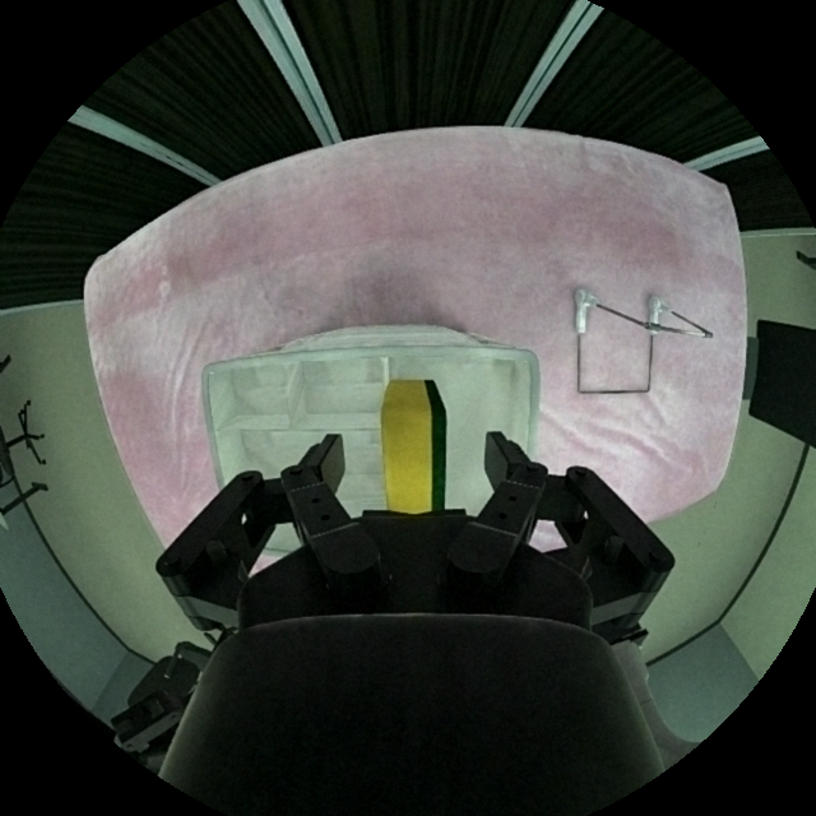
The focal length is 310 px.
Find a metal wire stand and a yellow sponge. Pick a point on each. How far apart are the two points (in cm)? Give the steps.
Metal wire stand: at (655, 305), depth ≈ 33.7 cm
Yellow sponge: at (421, 448), depth ≈ 13.5 cm
Gap in the image plane ≈ 40.4 cm
Depth gap = 33.7 − 13.5 = 20.2 cm
Distance = √(gap in the image plane² + depth gap²) = √(40.4² + 20.2²) = 45.2 cm
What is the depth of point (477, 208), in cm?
33.2
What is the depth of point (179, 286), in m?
0.36
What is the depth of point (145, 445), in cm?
44.6
